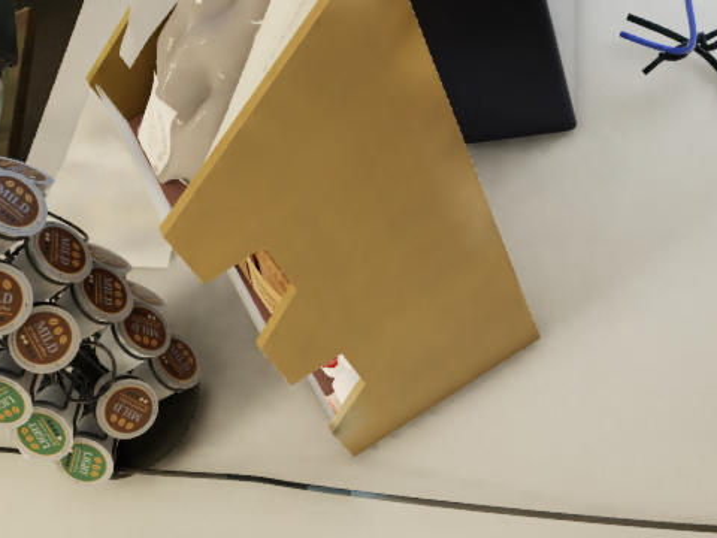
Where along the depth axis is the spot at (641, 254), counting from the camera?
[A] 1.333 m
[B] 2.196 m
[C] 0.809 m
C
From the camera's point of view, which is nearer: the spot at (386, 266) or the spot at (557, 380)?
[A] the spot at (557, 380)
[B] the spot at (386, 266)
B
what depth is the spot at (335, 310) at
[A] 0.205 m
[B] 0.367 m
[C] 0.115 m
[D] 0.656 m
D
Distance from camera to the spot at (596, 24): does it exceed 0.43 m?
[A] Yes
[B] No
A
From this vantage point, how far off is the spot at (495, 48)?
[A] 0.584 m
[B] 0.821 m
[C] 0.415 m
B
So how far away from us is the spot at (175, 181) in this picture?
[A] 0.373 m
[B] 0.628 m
B
